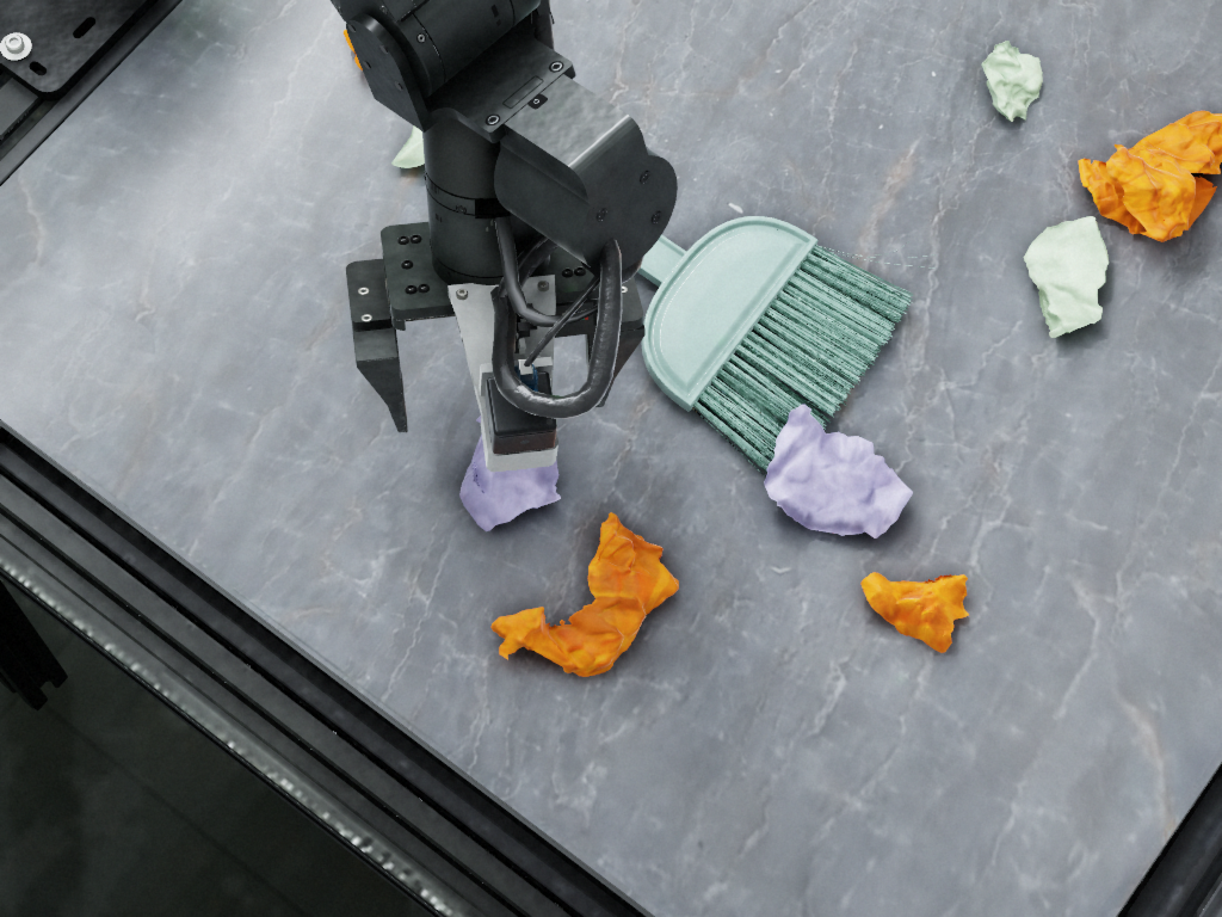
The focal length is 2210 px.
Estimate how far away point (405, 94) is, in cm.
94.6
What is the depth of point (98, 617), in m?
1.159
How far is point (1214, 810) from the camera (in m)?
1.138
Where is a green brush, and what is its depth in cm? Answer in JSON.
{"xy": [734, 264], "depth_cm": 119.8}
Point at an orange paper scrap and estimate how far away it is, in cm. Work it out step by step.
Position in the image: (611, 622)
Endpoints: (541, 654), (658, 545)
Size in pixels = sqrt((658 - 541)^2 + (654 - 545)^2) = 160 px
True size ≈ 8.4 cm
Distance from the camera = focal length * true size / size in pixels = 2210 * 8.4 / 160 = 116.0 cm
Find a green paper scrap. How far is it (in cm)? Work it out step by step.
Position in the image: (1075, 262)
Endpoints: (1037, 287), (1108, 263)
Size in pixels = sqrt((1108 - 1037)^2 + (287 - 263)^2) = 75 px
True size ≈ 4.2 cm
Distance from the camera = focal length * true size / size in pixels = 2210 * 4.2 / 75 = 123.8 cm
